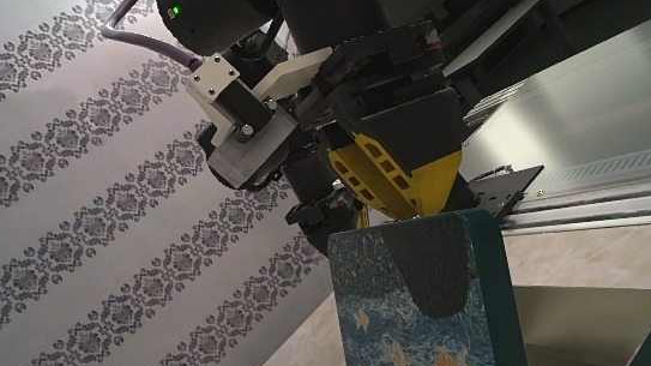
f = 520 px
(1) camera-to-surface at (76, 316) minus camera-to-surface at (315, 66), in cm? Answer in JSON.
Solution: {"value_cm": 56.8}
(2) how far away is the surface at (240, 16) from the camera in this shot
(in cm) Answer in JSON.
Solution: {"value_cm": 32.3}
(3) Quick one: depth of the surface at (228, 139), in cm? Answer in JSON.
Solution: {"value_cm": 26.2}
(4) Estimate how far from the lens the surface at (150, 347) is. (in cm) Answer in JSON.
Solution: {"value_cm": 87.3}
